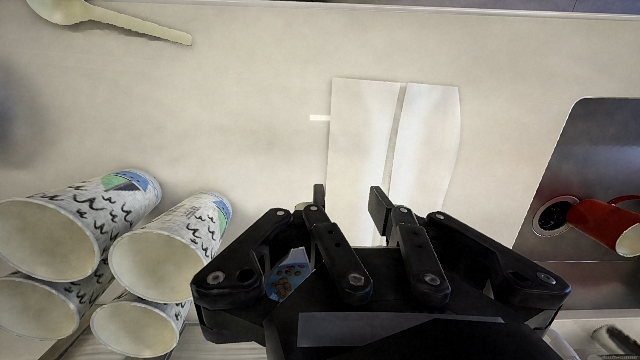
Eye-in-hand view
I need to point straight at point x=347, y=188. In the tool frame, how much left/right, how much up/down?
To center point x=347, y=188 on the tool axis, the gripper moves 22 millimetres to the right and 46 millimetres down.
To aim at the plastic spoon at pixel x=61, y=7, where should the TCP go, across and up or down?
Jog 274 millimetres to the left and 155 millimetres up.
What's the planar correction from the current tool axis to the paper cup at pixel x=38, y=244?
To line the gripper up with the paper cup at pixel x=38, y=244 in its own frame, it should move 295 millimetres to the left and 63 millimetres down.
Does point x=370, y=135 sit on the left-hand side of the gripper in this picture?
no
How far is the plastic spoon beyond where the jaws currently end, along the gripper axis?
Looks like 121 millimetres.
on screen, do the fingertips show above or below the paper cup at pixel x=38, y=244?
In the picture, the fingertips are above the paper cup at pixel x=38, y=244.
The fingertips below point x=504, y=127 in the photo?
Yes.
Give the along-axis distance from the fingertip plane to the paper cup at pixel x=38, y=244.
31 millimetres ahead.
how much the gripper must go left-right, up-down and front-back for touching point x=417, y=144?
Shift 112 millimetres to the right, 13 millimetres up and 120 millimetres forward.
